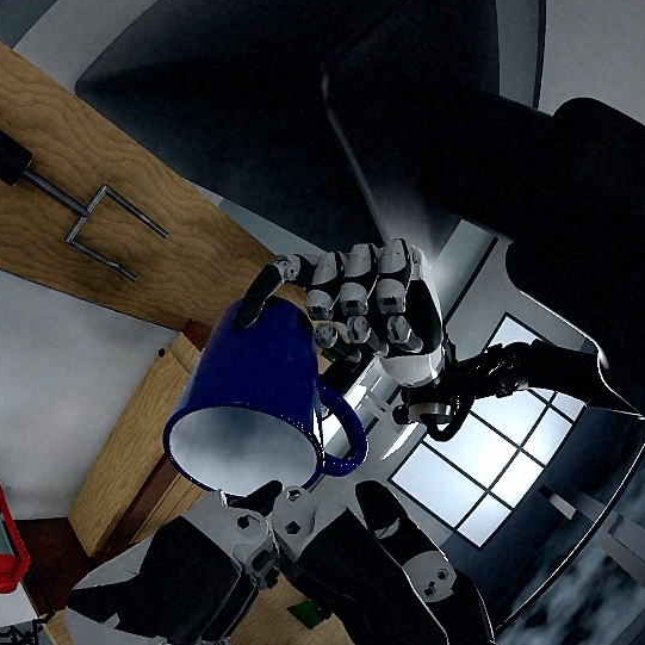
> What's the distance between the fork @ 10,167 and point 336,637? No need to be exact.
57 cm
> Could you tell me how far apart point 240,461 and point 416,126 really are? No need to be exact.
29 cm
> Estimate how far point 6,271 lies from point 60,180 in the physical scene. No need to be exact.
6 cm
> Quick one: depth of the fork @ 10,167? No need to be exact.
9 cm
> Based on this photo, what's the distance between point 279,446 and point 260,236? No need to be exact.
122 cm
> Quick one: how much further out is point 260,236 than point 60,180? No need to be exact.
117 cm
